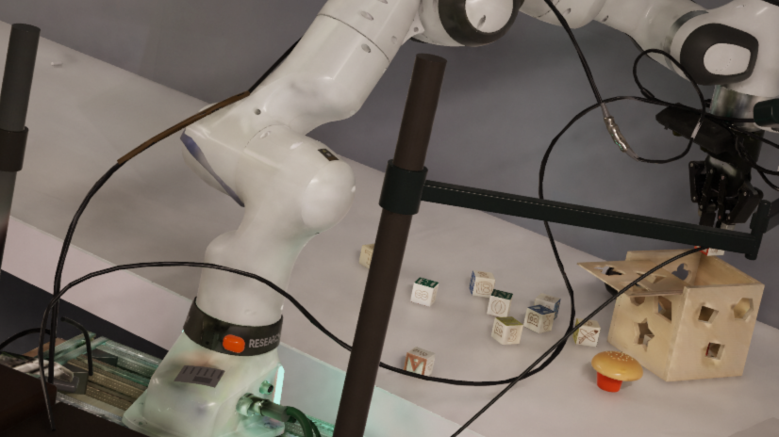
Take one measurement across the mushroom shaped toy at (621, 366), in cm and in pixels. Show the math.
True size ≈ 7.0 cm
Opposite edges: (593, 357), (643, 374)
Size in the image = √((643 - 593)² + (374 - 357)²) = 53 px
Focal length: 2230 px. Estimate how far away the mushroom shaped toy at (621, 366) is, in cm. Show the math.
Depth = focal length · true size / size in the image = 2230 · 7.0 / 53 = 294.5 cm
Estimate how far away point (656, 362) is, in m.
3.12
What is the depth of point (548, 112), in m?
3.59
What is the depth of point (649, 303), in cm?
313.4
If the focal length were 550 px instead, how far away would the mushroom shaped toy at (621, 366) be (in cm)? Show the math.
Depth = focal length · true size / size in the image = 550 · 7.0 / 53 = 72.6 cm
